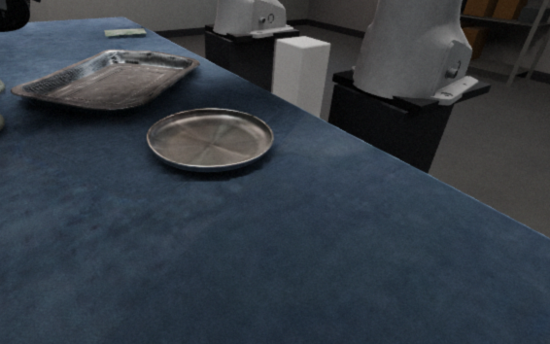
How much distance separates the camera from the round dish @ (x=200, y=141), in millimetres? about 370 mm
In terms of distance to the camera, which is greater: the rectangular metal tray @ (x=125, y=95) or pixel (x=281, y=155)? the rectangular metal tray @ (x=125, y=95)
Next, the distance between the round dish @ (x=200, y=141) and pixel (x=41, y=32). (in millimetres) about 713 mm
